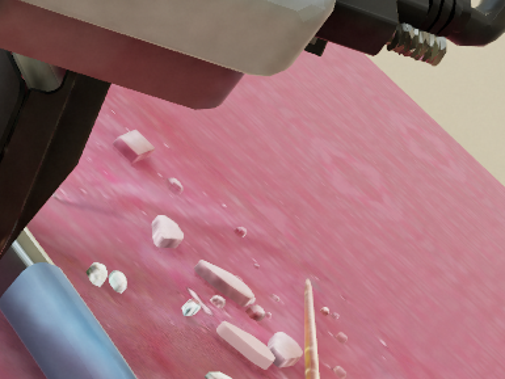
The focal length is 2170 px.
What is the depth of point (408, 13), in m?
0.312
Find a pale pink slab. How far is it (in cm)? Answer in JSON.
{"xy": [226, 279], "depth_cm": 58.4}
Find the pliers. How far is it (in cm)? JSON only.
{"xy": [28, 306], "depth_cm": 45.3}
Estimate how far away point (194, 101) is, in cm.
30.6
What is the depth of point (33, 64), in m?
0.380
